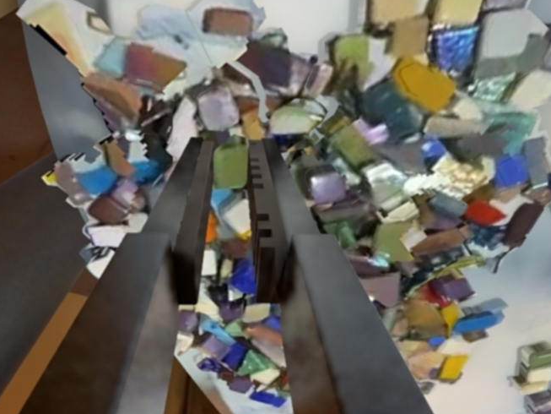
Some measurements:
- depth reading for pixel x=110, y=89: 7.4 cm
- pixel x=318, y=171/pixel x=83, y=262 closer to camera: pixel x=318, y=171
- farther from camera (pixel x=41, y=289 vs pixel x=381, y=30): pixel x=41, y=289
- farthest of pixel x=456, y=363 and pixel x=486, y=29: pixel x=456, y=363
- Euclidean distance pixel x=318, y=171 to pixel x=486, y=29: 6.2 cm
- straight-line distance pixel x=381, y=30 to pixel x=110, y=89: 8.2 cm
